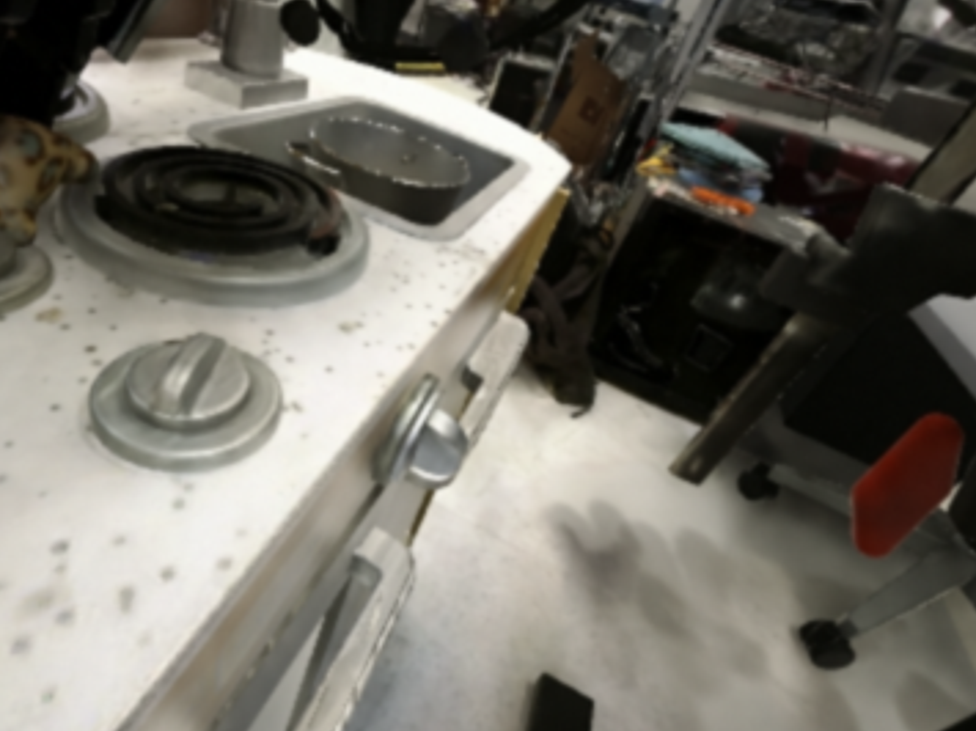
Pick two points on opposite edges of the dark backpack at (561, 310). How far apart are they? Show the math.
Actual size ≈ 32.4 cm
Endpoints: (551, 395), (570, 242)
Size in the image = sqrt((570 - 551)^2 + (395 - 242)^2) = 154 px
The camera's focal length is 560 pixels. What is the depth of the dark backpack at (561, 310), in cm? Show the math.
Depth = focal length * actual size / size in the image = 560 * 32.4 / 154 = 117.8 cm
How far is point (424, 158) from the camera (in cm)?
49.5
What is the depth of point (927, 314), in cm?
82.8
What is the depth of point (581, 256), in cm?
113.5
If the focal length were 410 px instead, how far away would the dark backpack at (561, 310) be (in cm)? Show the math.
Depth = focal length * actual size / size in the image = 410 * 32.4 / 154 = 86.3 cm
